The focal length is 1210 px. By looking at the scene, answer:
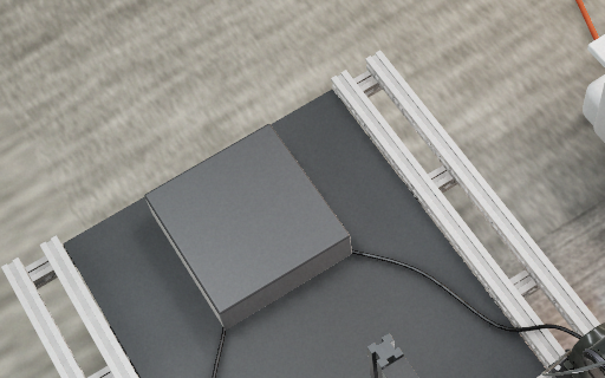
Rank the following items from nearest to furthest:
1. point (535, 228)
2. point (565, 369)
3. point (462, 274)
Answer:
point (565, 369) → point (462, 274) → point (535, 228)

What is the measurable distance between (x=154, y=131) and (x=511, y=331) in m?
1.375

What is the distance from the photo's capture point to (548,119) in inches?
111.98

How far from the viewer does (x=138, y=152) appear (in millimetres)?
2902

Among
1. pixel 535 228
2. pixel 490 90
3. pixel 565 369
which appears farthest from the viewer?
pixel 490 90

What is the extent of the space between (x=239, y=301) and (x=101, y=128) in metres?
1.273

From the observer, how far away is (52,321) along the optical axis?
183.8 centimetres

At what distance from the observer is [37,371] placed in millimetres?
2666

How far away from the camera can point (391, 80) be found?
1989 mm

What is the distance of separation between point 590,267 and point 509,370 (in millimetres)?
964

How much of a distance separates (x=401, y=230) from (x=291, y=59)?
1.184 meters

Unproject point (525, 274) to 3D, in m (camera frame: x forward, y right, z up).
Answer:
(1.837, 0.339, -0.130)

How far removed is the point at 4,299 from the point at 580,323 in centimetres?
147.3

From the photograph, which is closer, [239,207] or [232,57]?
[239,207]

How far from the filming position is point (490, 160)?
2809 millimetres

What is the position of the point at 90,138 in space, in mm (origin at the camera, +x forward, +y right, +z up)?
(2933, -516, 122)

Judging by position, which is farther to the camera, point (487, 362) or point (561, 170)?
point (561, 170)

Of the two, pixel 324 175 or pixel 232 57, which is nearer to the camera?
pixel 324 175

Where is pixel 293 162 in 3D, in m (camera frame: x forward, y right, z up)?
(1.877, -0.014, 0.041)

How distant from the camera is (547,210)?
273.6 cm

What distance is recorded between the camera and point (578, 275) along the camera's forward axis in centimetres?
265.7

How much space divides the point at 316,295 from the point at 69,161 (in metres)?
1.235

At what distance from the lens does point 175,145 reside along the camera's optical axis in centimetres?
290.2
